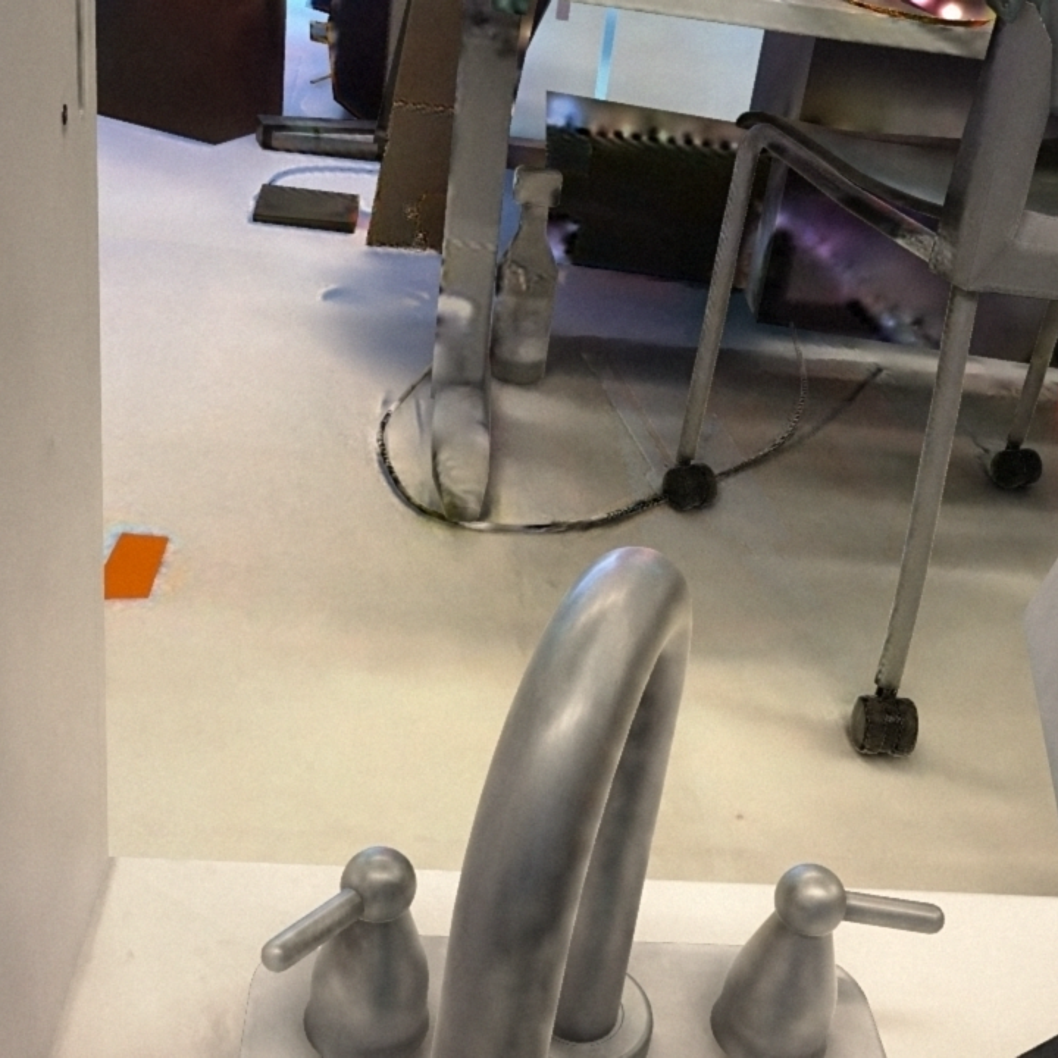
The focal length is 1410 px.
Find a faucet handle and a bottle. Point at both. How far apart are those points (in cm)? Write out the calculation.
Faucet handle: at (340, 1014), depth ~ 31.8 cm
Bottle: at (517, 325), depth ~ 182.7 cm
Offset across the image ~ 37.8 cm
Depth offset = 182.7 - 31.8 = 150.9 cm
Straight-line distance = sqrt(offset across the image**2 + depth offset**2) = sqrt(37.8**2 + 150.9**2) = 155.6 cm
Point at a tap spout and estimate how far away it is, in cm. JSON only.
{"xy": [600, 644], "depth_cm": 22.5}
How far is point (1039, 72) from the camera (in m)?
1.071
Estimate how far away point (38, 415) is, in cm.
26.8
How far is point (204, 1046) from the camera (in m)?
0.341
